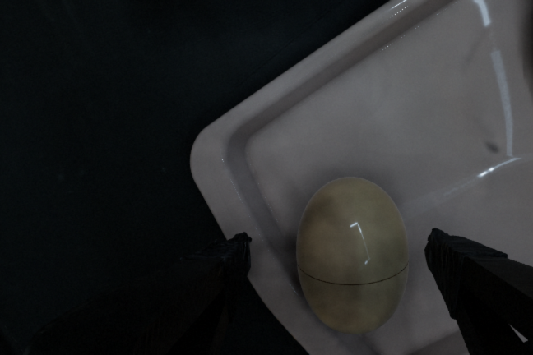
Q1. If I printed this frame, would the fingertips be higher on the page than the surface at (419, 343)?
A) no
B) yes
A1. B

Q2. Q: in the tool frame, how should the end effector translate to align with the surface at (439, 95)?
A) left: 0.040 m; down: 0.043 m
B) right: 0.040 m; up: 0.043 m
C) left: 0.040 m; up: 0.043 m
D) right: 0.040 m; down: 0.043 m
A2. B

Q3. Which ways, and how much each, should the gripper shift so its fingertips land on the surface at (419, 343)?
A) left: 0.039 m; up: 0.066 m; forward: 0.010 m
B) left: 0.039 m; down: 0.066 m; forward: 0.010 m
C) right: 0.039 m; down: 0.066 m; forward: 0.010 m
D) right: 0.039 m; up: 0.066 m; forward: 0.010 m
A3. C

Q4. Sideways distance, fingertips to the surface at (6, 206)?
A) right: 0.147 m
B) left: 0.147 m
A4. B

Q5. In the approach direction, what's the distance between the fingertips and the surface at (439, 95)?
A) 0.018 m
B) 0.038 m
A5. B

